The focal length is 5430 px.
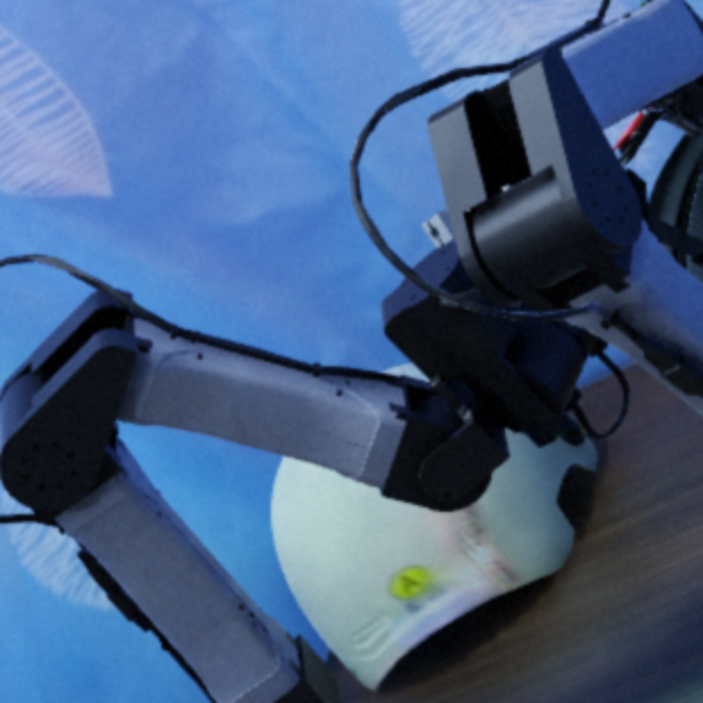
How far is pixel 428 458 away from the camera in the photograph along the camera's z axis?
11.262ft

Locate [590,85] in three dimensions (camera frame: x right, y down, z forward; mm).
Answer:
(141, -158, 3214)

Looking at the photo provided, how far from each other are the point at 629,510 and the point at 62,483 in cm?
51.0

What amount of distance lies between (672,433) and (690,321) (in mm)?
607

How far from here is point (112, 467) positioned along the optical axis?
3425 millimetres

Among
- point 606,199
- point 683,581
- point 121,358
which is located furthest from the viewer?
point 683,581

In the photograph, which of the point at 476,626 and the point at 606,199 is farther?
the point at 476,626

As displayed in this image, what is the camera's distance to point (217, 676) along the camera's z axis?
3.501m

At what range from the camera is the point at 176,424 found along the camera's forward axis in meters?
3.424

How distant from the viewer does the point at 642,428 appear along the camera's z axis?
384.1cm

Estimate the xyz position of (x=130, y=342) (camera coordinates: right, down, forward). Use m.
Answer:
(-0.137, -0.006, 3.391)

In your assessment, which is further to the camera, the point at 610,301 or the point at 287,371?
the point at 287,371

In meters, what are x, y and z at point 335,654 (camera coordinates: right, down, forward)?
(-0.011, 0.213, 3.837)

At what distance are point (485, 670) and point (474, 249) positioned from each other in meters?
0.631

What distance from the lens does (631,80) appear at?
3.256m

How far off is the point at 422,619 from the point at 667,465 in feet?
0.663

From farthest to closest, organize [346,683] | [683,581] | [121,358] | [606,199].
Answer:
[346,683]
[683,581]
[121,358]
[606,199]

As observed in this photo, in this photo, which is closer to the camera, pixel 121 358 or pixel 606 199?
pixel 606 199

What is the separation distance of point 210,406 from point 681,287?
362mm

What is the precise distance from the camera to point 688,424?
149.50 inches

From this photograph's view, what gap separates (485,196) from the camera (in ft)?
10.379

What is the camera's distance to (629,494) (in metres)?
3.780

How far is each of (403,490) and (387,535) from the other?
0.296 m
